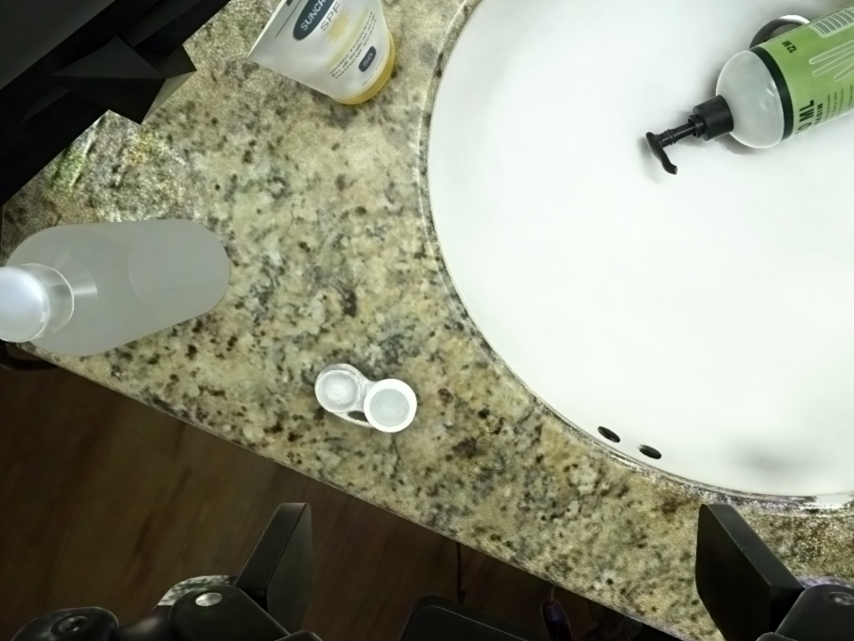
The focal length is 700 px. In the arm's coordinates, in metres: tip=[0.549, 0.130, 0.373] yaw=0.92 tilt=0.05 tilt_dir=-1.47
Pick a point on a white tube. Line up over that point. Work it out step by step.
White tube: at (333, 38)
Going straight down, the gripper lands at: (490, 304)
Gap right in the image ≈ -0.066 m
Gap up in the image ≈ 0.138 m
Image right, in the arm's axes = (cos(yaw), sin(yaw)) = (cos(0.92), sin(0.92)) = (0.606, 0.796)
Image up, in the arm's axes = (-sin(yaw), cos(yaw)) = (-0.796, 0.606)
Move = gap right × image right + gap up × image up = -0.066 × (0.606, 0.796) + 0.138 × (-0.796, 0.606) = (-0.150, 0.031) m
Target = tip + move = (0.549, 0.130) + (-0.150, 0.031) = (0.399, 0.161) m
Length of the move = √((-0.150)² + 0.031²) = 0.153 m
Lined up before moving (within 0.02 m)? 0.153 ≥ 0.02, so no
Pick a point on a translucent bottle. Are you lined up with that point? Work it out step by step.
Translucent bottle: at (184, 261)
Going straight down, the gripper lands at: (490, 304)
Gap right in the image ≈ -0.156 m
Gap up in the image ≈ 0.042 m
Image right, in the arm's axes = (cos(yaw), sin(yaw)) = (cos(0.92), sin(0.92)) = (0.606, 0.796)
Image up, in the arm's axes = (-sin(yaw), cos(yaw)) = (-0.796, 0.606)
Move = gap right × image right + gap up × image up = -0.156 × (0.606, 0.796) + 0.042 × (-0.796, 0.606) = (-0.128, -0.099) m
Target = tip + move = (0.549, 0.130) + (-0.128, -0.099) = (0.421, 0.031) m
Length of the move = √((-0.128)² + (-0.099)²) = 0.162 m
Lined up (within 0.02 m)? 0.162 ≥ 0.02, so no
